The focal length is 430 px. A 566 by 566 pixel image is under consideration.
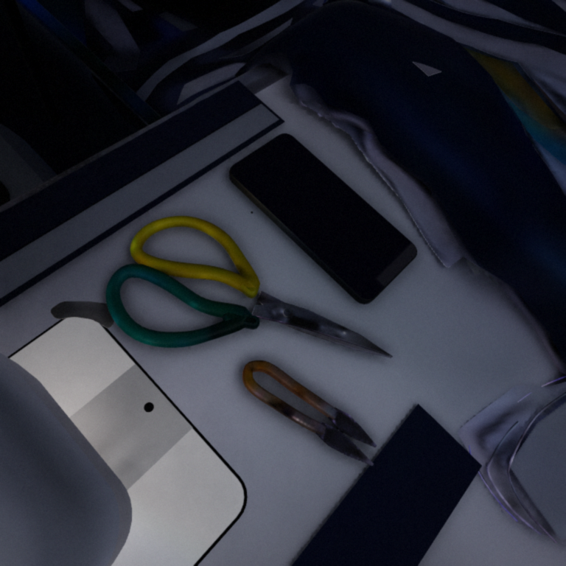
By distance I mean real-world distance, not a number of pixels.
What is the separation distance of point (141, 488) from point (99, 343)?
9.7cm

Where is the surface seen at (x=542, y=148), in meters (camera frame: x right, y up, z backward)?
(0.263, 0.137, -0.439)

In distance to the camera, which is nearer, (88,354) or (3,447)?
(3,447)

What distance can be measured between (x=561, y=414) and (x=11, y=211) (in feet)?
1.415

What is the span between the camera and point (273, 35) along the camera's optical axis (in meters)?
0.713

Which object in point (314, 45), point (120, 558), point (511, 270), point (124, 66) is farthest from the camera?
point (124, 66)

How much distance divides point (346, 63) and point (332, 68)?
14 millimetres

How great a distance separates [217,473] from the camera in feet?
0.892

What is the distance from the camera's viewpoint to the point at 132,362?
11.44 inches

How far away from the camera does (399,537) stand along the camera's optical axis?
0.894 feet

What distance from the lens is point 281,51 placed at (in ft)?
1.348

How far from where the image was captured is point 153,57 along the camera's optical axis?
674 millimetres

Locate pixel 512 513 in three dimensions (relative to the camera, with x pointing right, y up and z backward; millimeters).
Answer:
(155, -156, -292)

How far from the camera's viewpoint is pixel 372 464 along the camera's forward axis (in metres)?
0.284

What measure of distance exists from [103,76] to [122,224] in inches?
16.13

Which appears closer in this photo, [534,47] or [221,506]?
[221,506]

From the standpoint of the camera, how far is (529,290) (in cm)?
35.2
